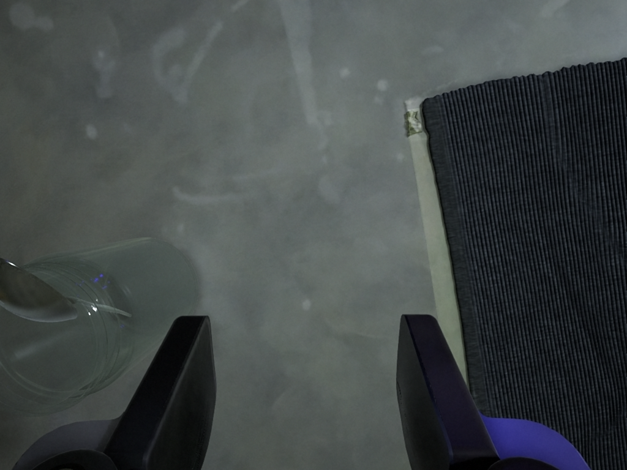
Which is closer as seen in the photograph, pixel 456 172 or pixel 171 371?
pixel 171 371

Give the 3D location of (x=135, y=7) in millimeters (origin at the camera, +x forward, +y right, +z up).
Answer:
(312, -128, 164)

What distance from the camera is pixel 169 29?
0.312 m

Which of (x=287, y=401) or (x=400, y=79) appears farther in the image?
(x=287, y=401)

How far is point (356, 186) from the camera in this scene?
314 millimetres

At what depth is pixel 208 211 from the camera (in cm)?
32.1

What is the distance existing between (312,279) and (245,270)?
51mm

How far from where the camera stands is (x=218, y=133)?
31.6 cm

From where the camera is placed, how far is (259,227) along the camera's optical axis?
32.0cm

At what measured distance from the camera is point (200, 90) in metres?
0.314

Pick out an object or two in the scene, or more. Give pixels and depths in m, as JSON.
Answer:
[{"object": "spoon", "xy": [26, 305], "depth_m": 0.171}]

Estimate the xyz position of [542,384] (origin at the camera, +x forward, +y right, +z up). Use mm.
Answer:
(315, 166, -109)

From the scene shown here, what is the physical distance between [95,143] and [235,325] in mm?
171

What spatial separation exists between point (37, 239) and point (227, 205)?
14.9cm

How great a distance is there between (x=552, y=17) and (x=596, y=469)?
325mm

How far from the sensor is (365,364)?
0.323 meters

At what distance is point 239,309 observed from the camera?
325 millimetres

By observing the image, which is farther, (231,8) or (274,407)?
(274,407)
